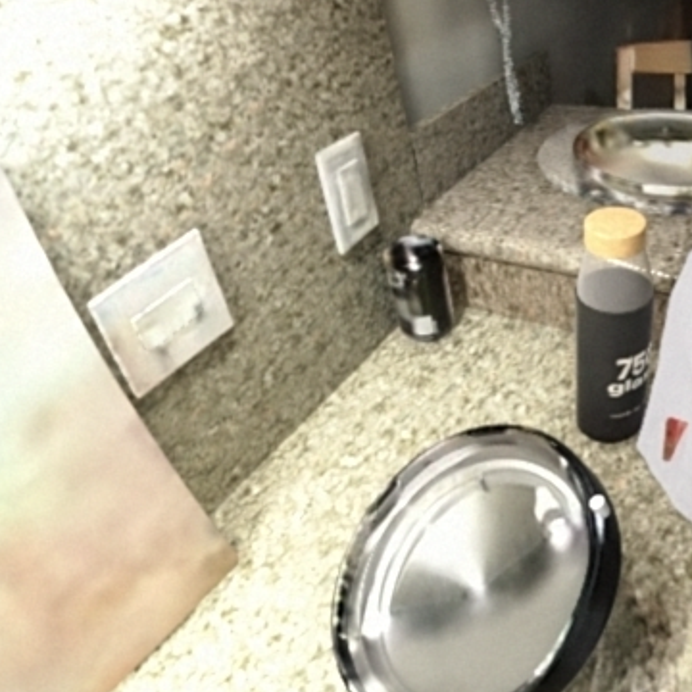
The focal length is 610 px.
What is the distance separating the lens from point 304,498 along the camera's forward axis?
597mm

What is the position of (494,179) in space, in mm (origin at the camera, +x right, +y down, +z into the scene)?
(205, -228, 796)

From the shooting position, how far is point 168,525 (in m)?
0.487

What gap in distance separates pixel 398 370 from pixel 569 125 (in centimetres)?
51.2

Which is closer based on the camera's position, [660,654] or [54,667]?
[660,654]

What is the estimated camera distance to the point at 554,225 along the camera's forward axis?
2.182ft

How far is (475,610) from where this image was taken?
1.356ft

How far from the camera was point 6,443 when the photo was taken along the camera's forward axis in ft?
1.252

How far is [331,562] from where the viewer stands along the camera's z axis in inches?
20.88

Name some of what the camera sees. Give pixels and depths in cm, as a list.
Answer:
- dish [648, 166]: 71.0 cm

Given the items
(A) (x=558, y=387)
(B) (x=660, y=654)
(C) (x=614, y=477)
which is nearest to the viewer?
(B) (x=660, y=654)

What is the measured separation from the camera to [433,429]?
630 mm

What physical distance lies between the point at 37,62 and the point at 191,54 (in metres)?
0.137

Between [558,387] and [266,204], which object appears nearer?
[266,204]

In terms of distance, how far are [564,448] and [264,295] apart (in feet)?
1.074

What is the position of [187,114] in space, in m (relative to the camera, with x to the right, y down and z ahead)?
(-0.134, -0.187, 0.465)

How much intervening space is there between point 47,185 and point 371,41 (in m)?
0.392

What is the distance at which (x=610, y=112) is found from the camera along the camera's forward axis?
916 millimetres
